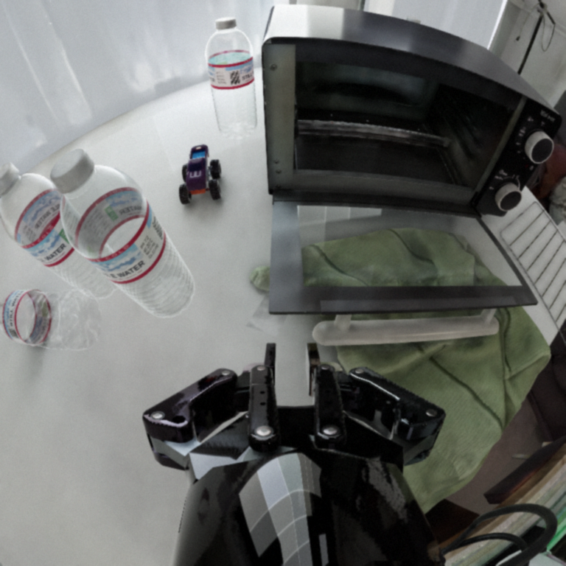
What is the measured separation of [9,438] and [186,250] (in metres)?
0.38

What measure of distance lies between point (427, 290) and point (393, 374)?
9.0cm

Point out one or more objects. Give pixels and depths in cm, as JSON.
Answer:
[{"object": "mini oven", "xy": [378, 144], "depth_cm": 36.9}, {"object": "toy monster truck", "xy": [196, 185], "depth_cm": 31.2}]

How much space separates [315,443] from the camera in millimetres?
90

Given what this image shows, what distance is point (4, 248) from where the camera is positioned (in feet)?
1.06

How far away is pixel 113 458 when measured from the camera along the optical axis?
21.6 centimetres

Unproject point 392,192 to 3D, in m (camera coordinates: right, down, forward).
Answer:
(0.138, -0.114, 0.320)

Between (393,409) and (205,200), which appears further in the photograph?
(205,200)

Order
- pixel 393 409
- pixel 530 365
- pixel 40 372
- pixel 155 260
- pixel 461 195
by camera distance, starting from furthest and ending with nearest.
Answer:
1. pixel 461 195
2. pixel 40 372
3. pixel 530 365
4. pixel 155 260
5. pixel 393 409

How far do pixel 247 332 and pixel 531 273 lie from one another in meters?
0.43

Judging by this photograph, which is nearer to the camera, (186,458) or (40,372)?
(186,458)

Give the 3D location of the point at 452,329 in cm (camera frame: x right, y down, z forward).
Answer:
(15.8, 4.3, 22.3)

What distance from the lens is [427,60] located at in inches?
6.78

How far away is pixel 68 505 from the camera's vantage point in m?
0.18

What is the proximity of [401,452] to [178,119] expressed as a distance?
22.07 inches

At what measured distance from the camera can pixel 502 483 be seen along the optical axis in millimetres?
268

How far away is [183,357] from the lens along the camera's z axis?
0.872ft

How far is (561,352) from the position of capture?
619mm
